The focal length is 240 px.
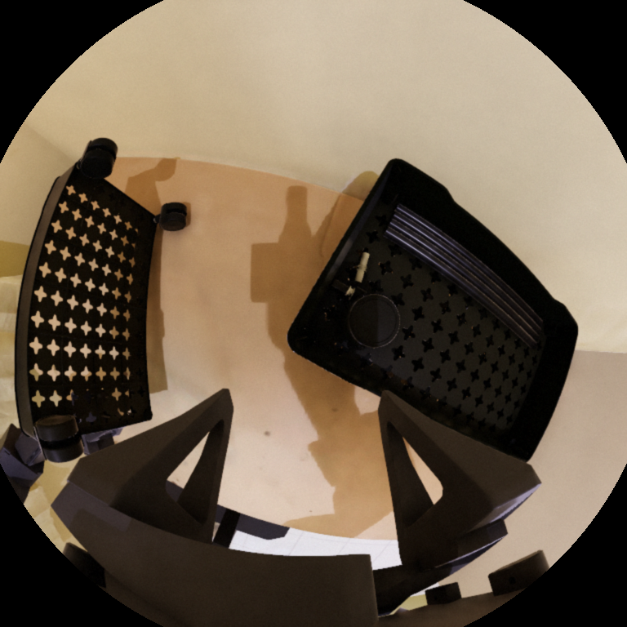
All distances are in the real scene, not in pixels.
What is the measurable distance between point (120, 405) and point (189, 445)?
259mm

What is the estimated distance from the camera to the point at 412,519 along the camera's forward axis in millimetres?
63

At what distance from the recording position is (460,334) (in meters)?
0.223

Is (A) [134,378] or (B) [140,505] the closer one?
(B) [140,505]

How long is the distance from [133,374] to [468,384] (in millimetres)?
411

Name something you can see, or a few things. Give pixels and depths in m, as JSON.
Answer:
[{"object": "rod", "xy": [497, 290], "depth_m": 0.217}, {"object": "black plastic crate", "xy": [127, 403], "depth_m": 0.225}]

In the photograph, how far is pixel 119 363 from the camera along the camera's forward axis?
0.227 metres

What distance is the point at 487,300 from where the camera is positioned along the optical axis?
0.215 meters

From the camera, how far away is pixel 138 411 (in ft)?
0.787

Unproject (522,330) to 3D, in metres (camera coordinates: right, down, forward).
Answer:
(0.256, 0.021, 0.215)

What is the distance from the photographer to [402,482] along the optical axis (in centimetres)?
7.5

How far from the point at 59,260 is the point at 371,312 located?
0.324 metres

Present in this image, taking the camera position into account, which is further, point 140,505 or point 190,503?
point 190,503

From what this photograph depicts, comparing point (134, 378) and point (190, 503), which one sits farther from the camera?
point (134, 378)

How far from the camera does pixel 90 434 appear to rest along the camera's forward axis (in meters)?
0.198

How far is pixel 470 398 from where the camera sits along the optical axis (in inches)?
8.66

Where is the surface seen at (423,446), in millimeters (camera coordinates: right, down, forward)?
(34, 41, 61)

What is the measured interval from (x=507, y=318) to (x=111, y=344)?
474 mm
